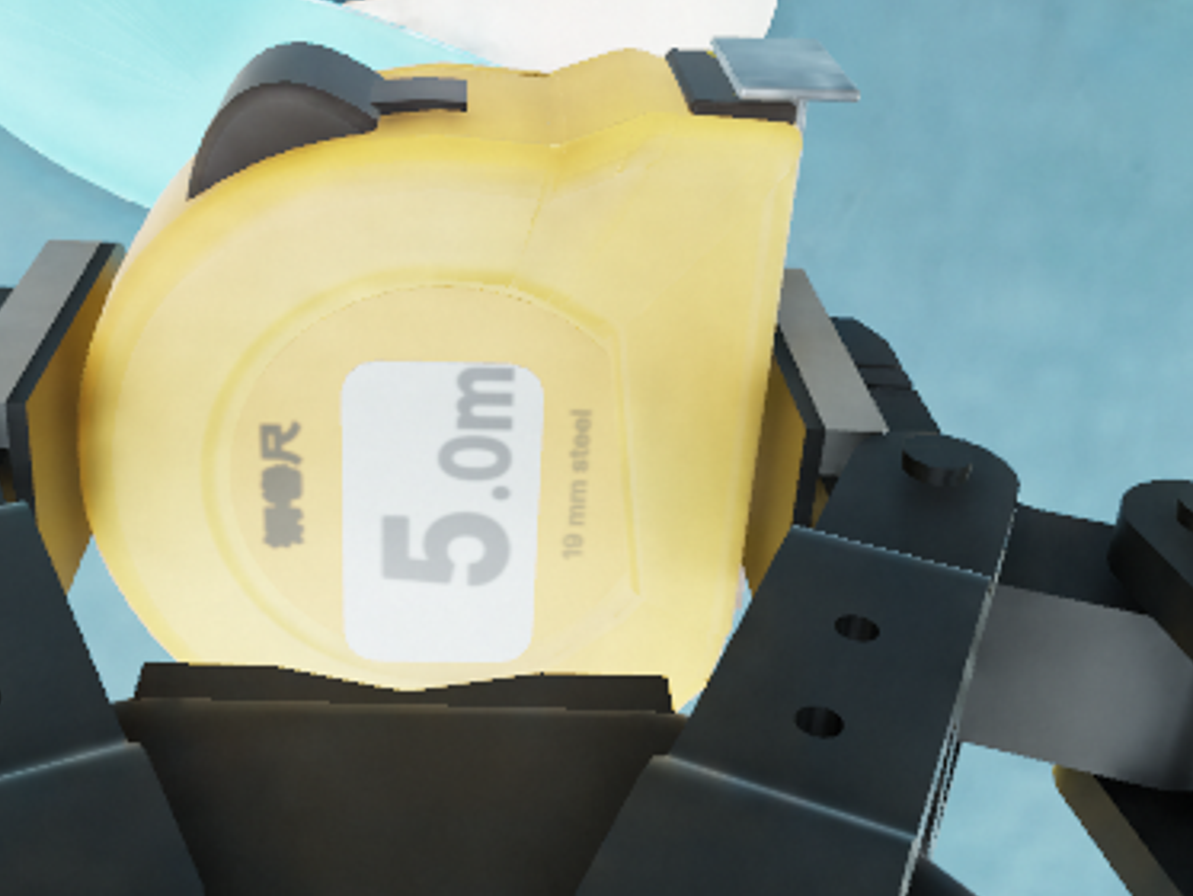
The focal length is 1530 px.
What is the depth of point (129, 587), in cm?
13.7
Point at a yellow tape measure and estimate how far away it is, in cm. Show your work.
Location: (446, 459)
Edges: (109, 300), (766, 385)
Size in pixels = sqrt((766 - 109)**2 + (385 - 300)**2) = 662 px
Real size ~ 5.5 cm
Depth = focal length * real size / size in pixels = 1530 * 5.5 / 662 = 12.7 cm
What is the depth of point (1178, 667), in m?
0.11
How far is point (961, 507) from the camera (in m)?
0.11
